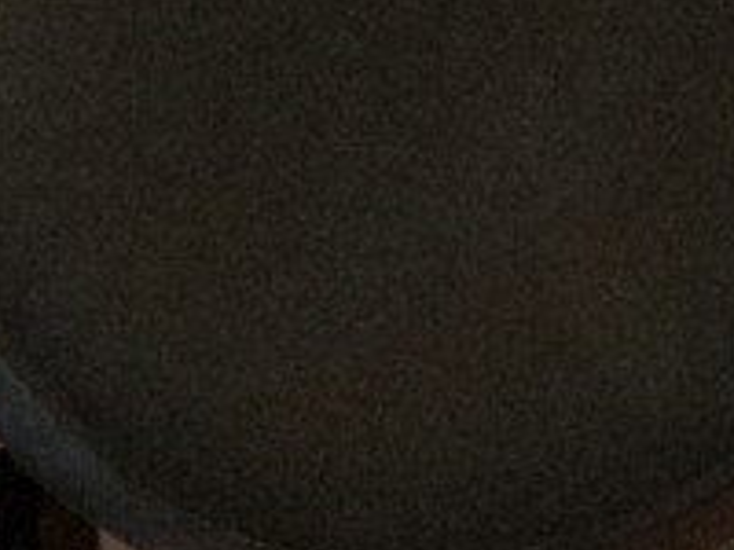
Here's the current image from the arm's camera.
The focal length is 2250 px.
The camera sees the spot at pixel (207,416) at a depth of 0.124 m.
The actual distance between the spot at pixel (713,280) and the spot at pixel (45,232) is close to 0.037 m.
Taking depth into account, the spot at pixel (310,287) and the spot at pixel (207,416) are 0.009 m apart.
